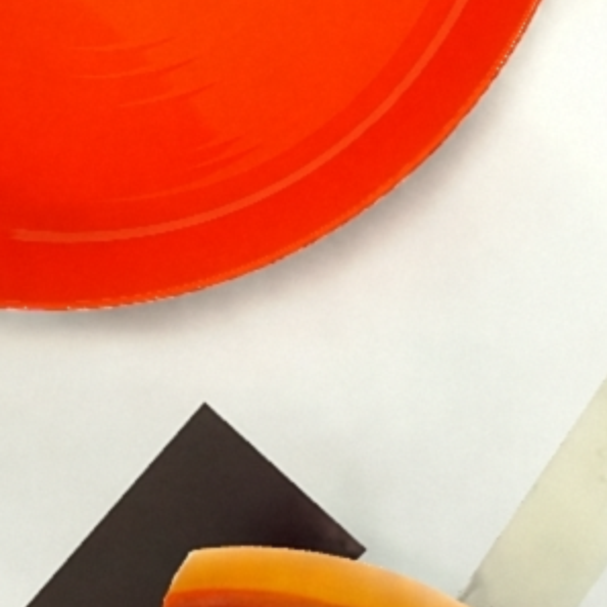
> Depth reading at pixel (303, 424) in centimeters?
14.4
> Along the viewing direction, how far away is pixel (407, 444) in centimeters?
14.2
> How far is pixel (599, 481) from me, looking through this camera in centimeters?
14.0
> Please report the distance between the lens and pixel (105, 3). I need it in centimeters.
12.7
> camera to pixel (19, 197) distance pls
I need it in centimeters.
13.6
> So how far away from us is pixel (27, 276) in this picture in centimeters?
12.6
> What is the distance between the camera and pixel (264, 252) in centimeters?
11.6
